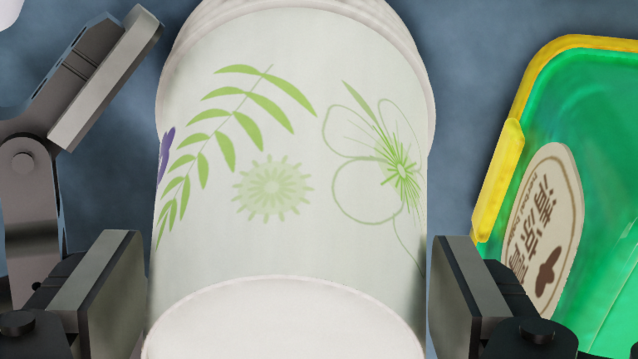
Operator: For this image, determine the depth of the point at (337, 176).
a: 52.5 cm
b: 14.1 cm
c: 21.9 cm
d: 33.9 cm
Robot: b
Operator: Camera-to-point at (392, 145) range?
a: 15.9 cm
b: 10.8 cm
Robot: a
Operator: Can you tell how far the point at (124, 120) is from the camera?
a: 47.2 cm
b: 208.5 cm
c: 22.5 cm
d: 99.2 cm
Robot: c
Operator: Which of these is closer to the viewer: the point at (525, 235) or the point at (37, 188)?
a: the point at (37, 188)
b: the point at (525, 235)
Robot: a
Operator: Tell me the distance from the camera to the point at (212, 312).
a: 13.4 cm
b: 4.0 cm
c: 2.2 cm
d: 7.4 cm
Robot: a
